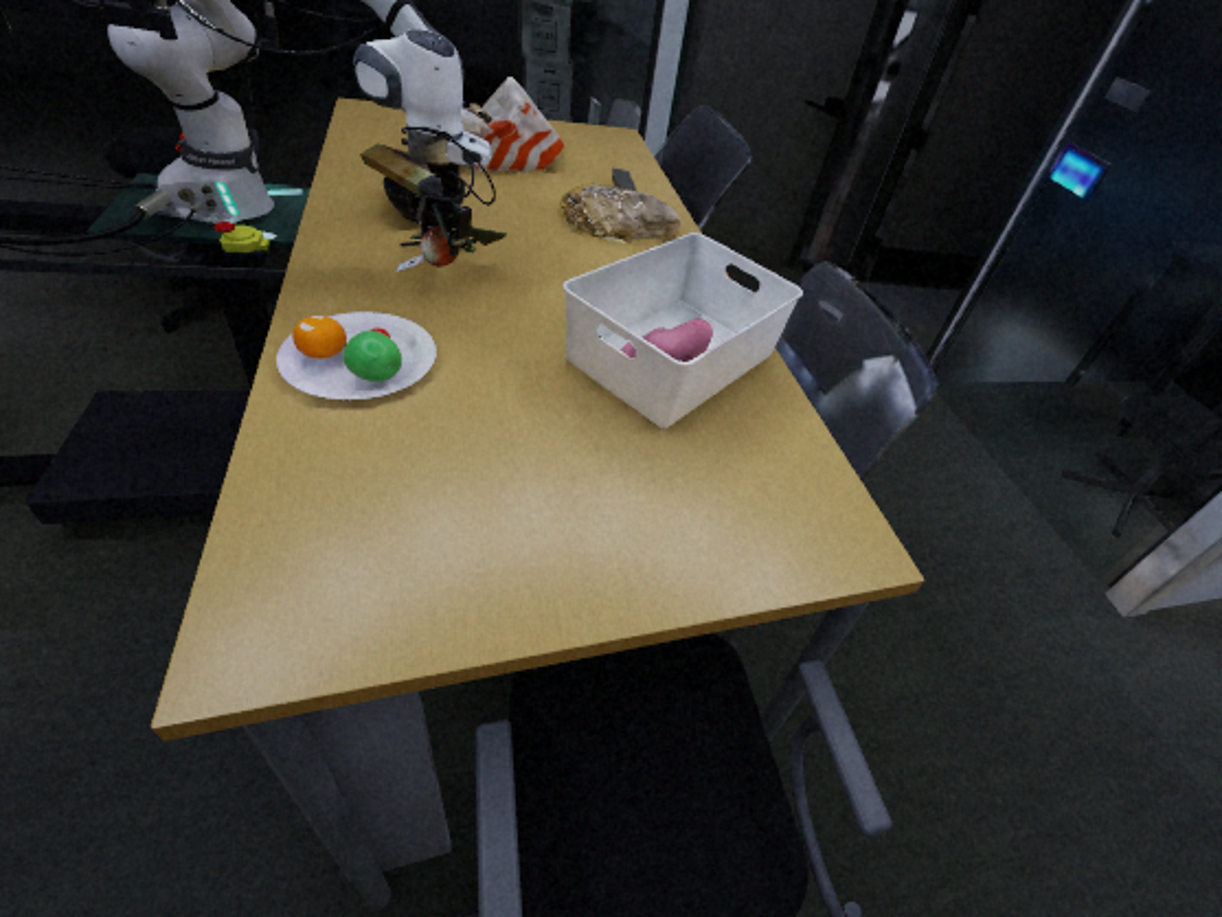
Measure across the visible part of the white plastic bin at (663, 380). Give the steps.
Real size: about 31.9 cm
Edges: (603, 265), (746, 370)
Size in the image = sqrt((746 - 603)^2 + (370 - 265)^2) = 177 px
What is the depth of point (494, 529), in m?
0.820
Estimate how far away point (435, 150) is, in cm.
100.5
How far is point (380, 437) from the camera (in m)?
0.897
